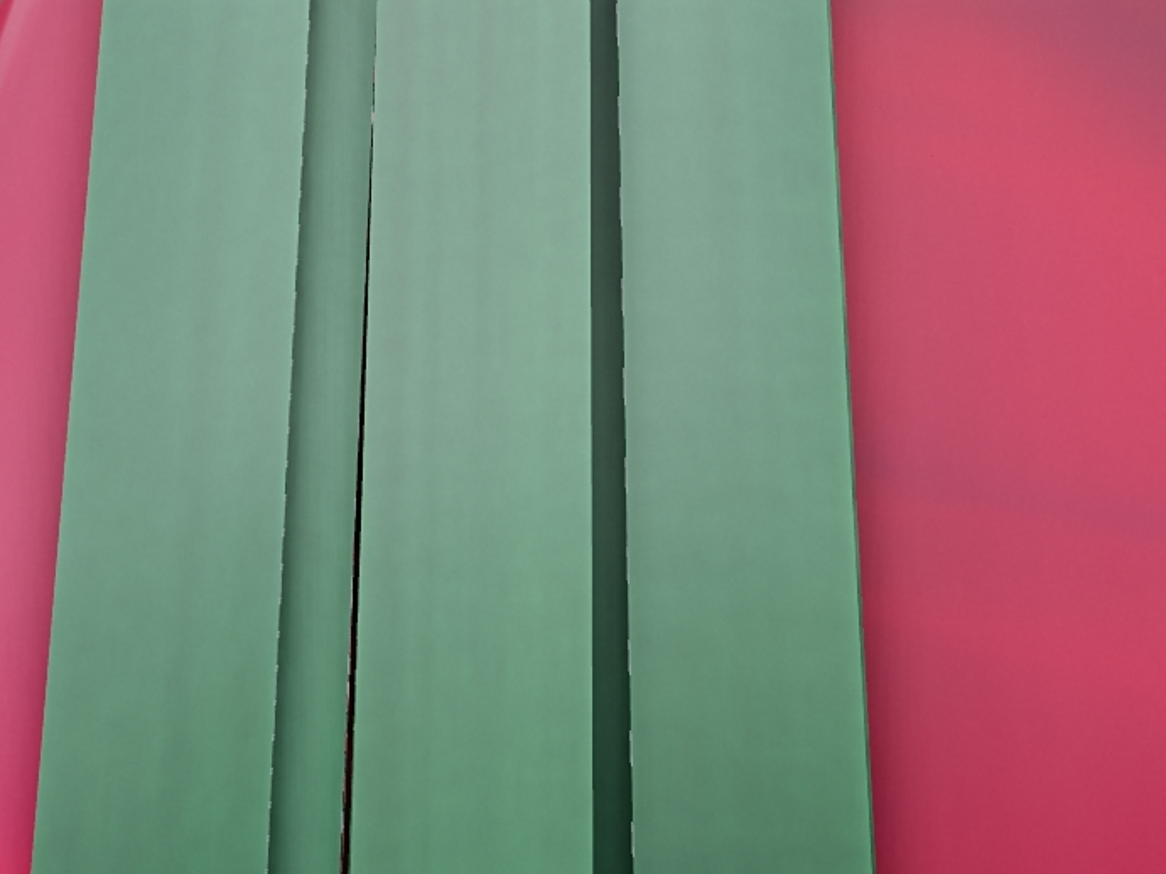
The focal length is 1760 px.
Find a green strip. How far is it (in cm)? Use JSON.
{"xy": [439, 707], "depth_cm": 11.6}
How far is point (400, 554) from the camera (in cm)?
11.9
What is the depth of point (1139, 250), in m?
0.138
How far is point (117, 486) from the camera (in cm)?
12.3
